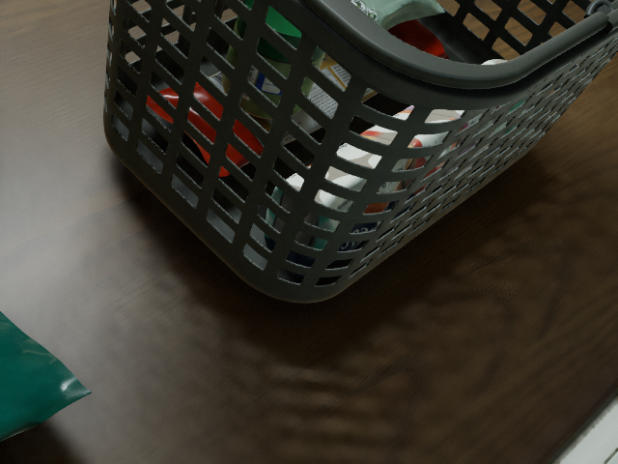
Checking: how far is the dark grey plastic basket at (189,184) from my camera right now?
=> Around 70.6 cm.
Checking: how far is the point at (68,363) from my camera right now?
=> Around 67.0 cm.
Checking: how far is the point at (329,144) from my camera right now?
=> Around 59.0 cm.
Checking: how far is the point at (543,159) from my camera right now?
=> Around 94.6 cm.
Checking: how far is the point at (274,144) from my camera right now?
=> Around 62.2 cm.
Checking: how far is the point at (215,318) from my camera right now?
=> Around 72.8 cm.
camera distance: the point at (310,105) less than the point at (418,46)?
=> Yep.
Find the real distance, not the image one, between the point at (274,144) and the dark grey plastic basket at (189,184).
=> Around 10.4 cm.
